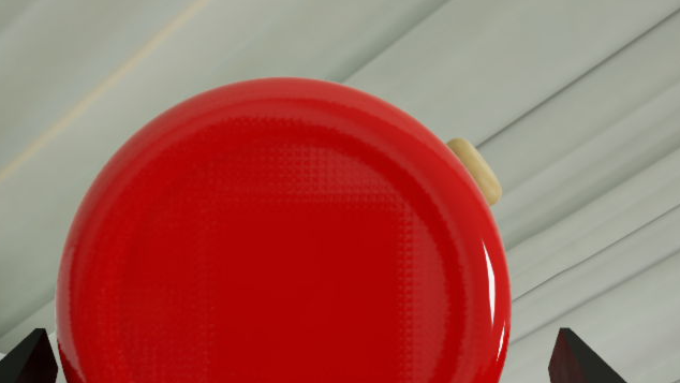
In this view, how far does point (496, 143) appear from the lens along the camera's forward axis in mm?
439

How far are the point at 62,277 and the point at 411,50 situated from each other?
273 mm

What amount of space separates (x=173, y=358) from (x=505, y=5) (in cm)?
29.0

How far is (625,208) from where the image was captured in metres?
0.57

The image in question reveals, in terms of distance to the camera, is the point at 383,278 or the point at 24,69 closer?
the point at 383,278

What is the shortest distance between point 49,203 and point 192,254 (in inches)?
10.73

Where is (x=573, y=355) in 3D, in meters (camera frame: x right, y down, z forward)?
(0.036, 0.025, 0.109)

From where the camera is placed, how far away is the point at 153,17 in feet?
0.93

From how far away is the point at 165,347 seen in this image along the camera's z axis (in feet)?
0.32

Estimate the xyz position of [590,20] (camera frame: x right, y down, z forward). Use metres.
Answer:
(0.132, -0.090, 0.373)

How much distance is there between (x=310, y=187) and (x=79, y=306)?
0.04 meters

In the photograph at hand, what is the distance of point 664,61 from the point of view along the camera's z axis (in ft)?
1.40

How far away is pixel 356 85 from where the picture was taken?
35.4 centimetres

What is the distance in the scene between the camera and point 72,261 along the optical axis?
0.321 feet

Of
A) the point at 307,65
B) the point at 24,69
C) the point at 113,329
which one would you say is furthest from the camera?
the point at 307,65

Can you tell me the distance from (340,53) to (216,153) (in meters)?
0.24

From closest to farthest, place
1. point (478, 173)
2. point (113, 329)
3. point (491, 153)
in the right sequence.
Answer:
point (113, 329), point (478, 173), point (491, 153)

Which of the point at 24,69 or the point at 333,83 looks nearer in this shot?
the point at 333,83

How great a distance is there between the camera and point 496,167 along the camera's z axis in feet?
1.50

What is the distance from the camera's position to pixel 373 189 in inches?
3.95

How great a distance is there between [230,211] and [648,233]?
579 mm

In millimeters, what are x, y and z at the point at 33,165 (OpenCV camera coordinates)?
(-143, -12, 322)

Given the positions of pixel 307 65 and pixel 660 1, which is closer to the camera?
pixel 307 65
